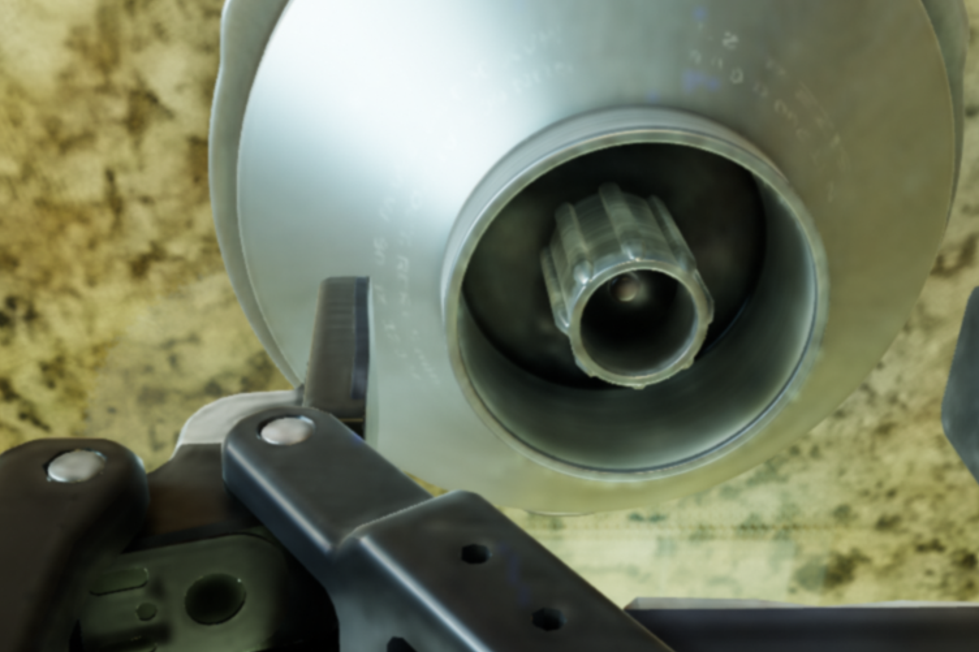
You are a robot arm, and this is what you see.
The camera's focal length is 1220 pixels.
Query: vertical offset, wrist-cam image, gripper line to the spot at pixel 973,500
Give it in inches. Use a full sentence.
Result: To bring the jaws onto the spot at pixel 973,500 vertically in the wrist view, the gripper should travel 3.6 inches down.
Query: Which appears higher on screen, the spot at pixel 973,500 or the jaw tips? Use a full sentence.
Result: The jaw tips are higher in the image.
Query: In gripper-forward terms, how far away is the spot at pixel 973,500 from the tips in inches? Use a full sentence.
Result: The gripper's remaining advance to be level with the spot at pixel 973,500 is 3.6 inches.
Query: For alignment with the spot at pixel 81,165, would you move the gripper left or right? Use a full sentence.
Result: Relative to the gripper, the spot at pixel 81,165 is on the left.
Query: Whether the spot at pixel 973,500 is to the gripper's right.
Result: Yes
